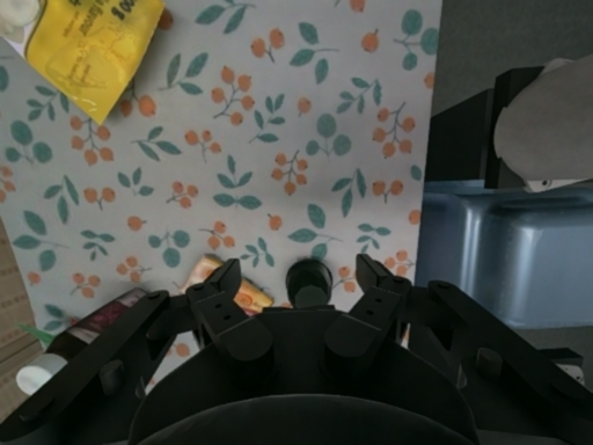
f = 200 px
The gripper-frame move from the fingertips to the black container located at x=306, y=283 is 1.3 cm to the right, 8.5 cm down and 12.5 cm forward.
I can touch pixel x=89, y=110 with my fingertips by moving 29.0 cm to the left, 16.0 cm up and 15.9 cm forward.
The off-center distance of pixel x=298, y=158 from the gripper centerline is 0.2 cm to the right.
From the current fingertip position, pixel x=528, y=188 is reached by moving 36.8 cm to the right, 5.2 cm up and 17.5 cm forward.
Measured along the approach axis, the fingertips are short of pixel x=298, y=158 by 19.5 cm.
